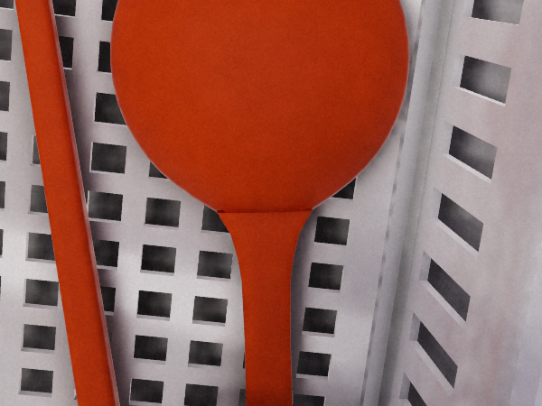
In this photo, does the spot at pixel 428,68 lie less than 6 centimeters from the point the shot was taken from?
No.

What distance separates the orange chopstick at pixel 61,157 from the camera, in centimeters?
14.6 centimeters, roughly.

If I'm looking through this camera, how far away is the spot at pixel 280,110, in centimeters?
The depth is 14.0 centimeters.

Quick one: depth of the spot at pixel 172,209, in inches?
It's about 6.4 inches away.

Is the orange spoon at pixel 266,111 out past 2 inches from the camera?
Yes.

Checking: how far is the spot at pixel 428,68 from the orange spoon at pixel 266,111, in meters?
Just about 0.029 meters.

